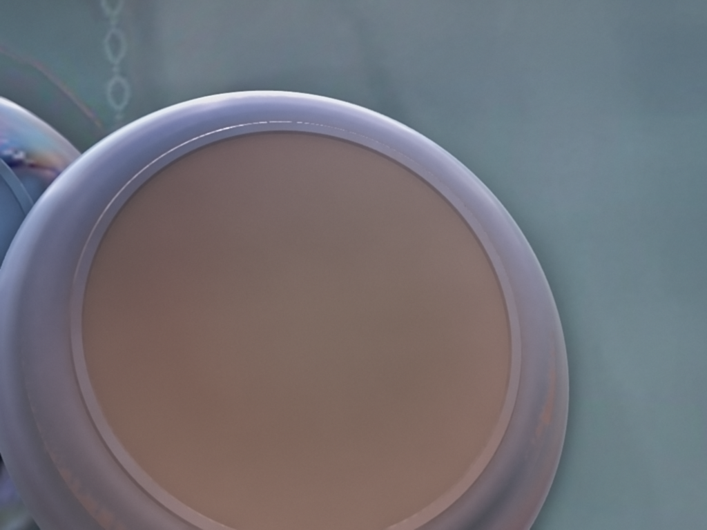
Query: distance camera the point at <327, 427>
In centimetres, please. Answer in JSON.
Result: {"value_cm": 49.3}
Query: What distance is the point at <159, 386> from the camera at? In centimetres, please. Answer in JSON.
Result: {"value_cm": 48.5}
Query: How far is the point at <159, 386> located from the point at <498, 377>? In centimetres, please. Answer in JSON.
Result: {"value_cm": 13.8}
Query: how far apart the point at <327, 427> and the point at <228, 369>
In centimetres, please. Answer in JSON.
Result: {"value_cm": 4.5}
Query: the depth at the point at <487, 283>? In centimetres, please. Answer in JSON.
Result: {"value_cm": 53.4}
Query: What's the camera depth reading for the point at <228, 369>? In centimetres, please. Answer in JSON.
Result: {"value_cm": 49.4}
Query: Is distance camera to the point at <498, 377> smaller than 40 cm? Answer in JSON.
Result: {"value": false}
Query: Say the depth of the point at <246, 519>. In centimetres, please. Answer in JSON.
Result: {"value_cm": 47.2}
